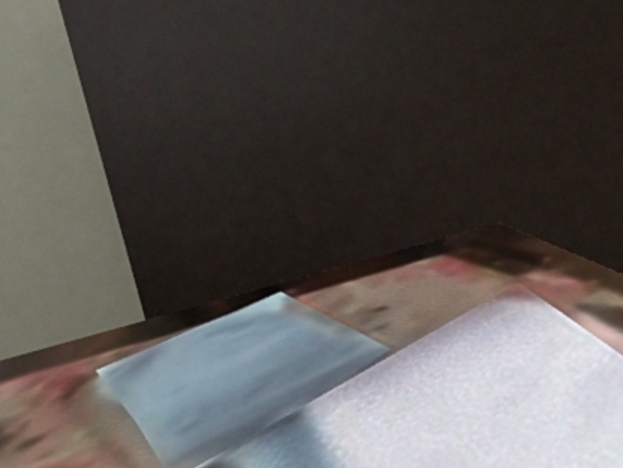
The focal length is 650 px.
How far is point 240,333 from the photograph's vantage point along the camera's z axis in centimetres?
43.6

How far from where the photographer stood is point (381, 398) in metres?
0.284

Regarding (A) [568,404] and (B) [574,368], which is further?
(B) [574,368]

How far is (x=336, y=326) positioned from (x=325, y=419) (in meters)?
0.155

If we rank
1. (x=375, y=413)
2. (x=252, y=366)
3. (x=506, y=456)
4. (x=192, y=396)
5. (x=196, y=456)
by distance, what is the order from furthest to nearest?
1. (x=252, y=366)
2. (x=192, y=396)
3. (x=196, y=456)
4. (x=375, y=413)
5. (x=506, y=456)

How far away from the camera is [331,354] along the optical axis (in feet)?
1.253

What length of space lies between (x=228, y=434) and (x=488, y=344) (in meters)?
0.136

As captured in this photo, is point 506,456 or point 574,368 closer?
point 506,456

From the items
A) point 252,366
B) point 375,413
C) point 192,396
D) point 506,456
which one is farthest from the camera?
point 252,366

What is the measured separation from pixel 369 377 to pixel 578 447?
111mm

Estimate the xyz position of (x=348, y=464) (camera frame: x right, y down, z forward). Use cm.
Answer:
(1.4, 9.0, 24.1)

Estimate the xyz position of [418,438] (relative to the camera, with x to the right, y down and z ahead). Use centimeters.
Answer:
(4.2, 8.2, 24.7)

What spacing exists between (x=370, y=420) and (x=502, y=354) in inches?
3.03

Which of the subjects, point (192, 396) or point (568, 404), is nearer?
point (568, 404)

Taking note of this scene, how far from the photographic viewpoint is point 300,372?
0.365 meters

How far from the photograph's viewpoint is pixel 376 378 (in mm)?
305

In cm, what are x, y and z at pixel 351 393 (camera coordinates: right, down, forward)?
(1.8, 7.6, 29.6)

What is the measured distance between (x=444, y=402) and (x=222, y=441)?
0.364 feet

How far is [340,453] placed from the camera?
0.249 metres

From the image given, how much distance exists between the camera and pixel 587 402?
250 mm

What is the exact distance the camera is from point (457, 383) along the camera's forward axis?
11.12 inches

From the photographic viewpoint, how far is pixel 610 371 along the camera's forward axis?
0.274m

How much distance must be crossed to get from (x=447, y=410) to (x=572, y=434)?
2.04 inches
